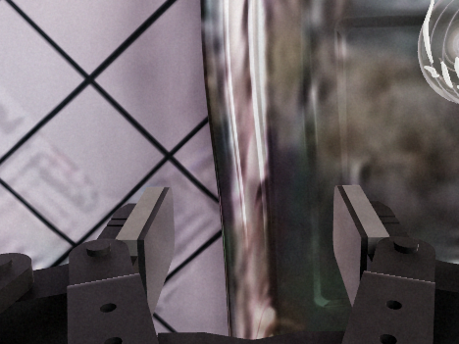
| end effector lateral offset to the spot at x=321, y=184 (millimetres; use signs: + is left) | -24 |
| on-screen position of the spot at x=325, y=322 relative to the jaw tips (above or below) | below |
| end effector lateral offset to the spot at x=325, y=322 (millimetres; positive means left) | -27 |
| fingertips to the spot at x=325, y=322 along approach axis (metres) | 0.04 |
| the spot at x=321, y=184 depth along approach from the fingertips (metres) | 0.04 |
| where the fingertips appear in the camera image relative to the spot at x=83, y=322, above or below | above |
